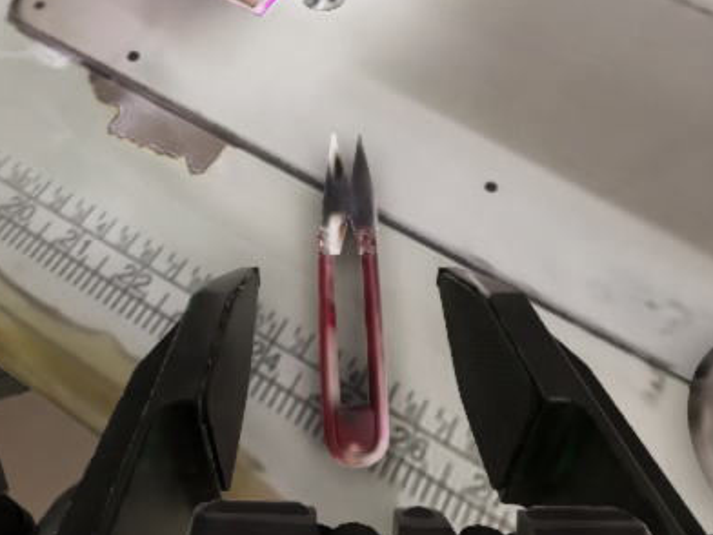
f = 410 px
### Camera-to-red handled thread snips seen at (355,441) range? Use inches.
4.5 inches

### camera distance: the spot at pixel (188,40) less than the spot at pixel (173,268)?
no

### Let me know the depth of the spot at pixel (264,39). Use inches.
6.6 inches

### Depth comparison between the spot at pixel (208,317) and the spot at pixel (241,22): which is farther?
the spot at pixel (241,22)

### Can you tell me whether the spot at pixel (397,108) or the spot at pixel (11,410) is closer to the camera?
the spot at pixel (397,108)

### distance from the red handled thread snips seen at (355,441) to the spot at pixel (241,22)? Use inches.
6.6 inches

